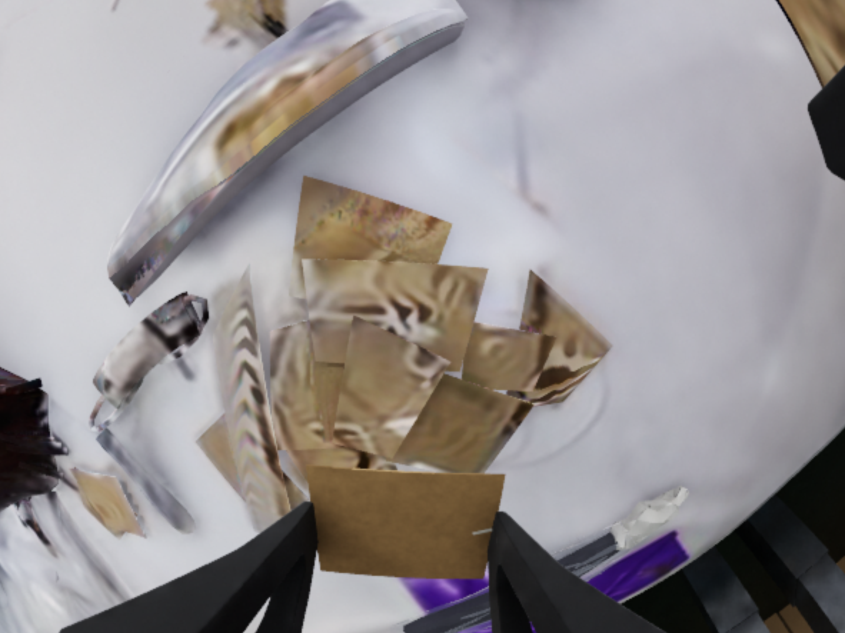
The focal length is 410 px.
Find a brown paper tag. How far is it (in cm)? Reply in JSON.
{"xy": [389, 517], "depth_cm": 10.4}
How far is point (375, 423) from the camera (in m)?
0.18
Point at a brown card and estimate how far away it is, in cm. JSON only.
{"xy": [376, 423], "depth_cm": 18.2}
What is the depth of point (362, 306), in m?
0.17
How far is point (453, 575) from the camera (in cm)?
11.2
